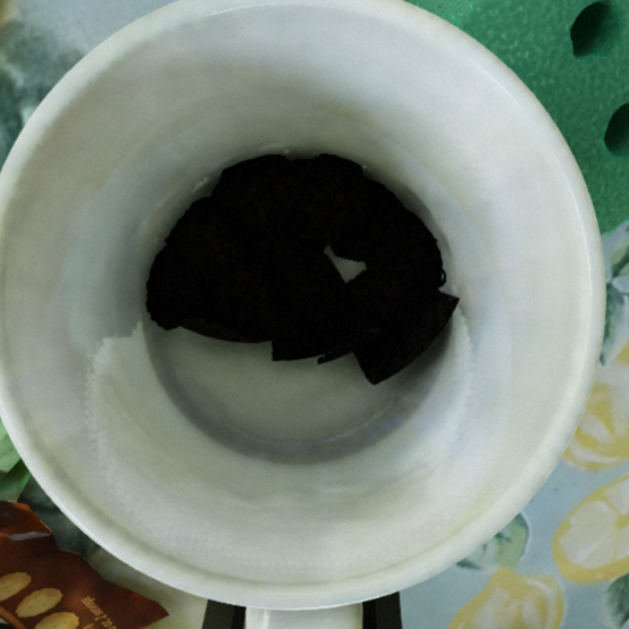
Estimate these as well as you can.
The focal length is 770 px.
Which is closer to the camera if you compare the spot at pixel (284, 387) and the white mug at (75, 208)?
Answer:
The white mug at (75, 208) is closer.
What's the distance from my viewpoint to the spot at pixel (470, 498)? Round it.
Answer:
Close to 11 centimetres.
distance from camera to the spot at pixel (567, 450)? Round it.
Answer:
That's 35 centimetres.
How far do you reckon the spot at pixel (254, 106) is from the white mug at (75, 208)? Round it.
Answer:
About 4 centimetres, straight-line.
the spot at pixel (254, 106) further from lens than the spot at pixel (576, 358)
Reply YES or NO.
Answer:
YES
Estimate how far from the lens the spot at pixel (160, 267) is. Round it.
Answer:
19 centimetres or so.
